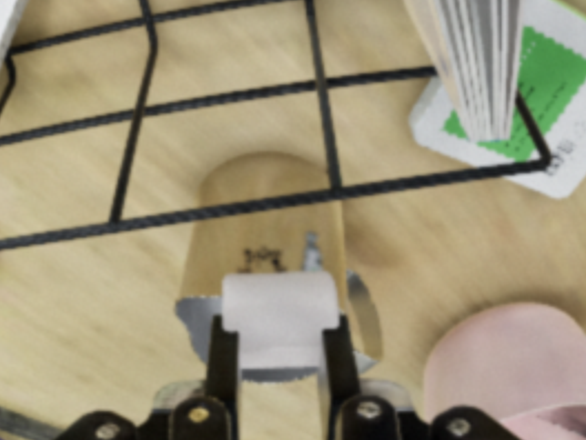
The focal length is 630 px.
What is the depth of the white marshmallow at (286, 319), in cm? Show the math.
Actual size ≈ 3.0 cm
Endpoints: (222, 322), (339, 317)
Apparent size = √((339 − 222)² + (322 − 317)²) = 117 px
Distance from the camera = focal length × actual size / apparent size = 630 × 3.0 / 117 = 16.2 cm
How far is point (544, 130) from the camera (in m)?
0.278
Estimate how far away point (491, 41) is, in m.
0.153
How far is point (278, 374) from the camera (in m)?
0.294
